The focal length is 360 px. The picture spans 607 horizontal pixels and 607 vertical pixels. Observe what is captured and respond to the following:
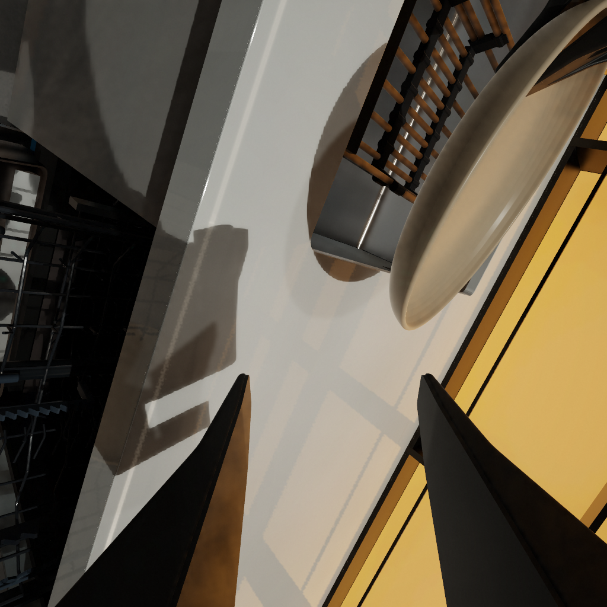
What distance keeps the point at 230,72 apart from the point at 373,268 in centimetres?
21.2

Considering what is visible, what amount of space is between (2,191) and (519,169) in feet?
2.388

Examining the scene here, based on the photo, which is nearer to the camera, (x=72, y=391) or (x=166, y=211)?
(x=166, y=211)

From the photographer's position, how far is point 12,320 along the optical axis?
2.388 ft

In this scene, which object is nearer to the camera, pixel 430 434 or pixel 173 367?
pixel 430 434

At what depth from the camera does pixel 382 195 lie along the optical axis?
2.259 ft

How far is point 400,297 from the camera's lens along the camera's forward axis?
0.191 m

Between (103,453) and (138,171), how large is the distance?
0.716 feet

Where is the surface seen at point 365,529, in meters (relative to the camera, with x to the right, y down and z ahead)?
(0.132, 0.479, 0.771)

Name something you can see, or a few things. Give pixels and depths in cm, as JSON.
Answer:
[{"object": "beige plate", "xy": [509, 172], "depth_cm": 27.7}, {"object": "black dish rack", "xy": [387, 143], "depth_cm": 41.7}, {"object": "dishwasher rack", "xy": [30, 587], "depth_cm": 51.3}]

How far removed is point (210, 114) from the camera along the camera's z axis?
7.91 inches

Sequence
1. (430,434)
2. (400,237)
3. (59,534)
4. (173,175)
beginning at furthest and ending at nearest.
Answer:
1. (59,534)
2. (173,175)
3. (400,237)
4. (430,434)

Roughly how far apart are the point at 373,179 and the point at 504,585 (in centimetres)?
41.2

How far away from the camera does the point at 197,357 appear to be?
24.9 centimetres

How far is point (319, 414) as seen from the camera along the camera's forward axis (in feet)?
1.337

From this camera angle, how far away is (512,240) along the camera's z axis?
1.991 feet

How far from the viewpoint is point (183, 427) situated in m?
0.269

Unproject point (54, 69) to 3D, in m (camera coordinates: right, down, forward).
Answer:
(-0.337, -0.316, 0.491)
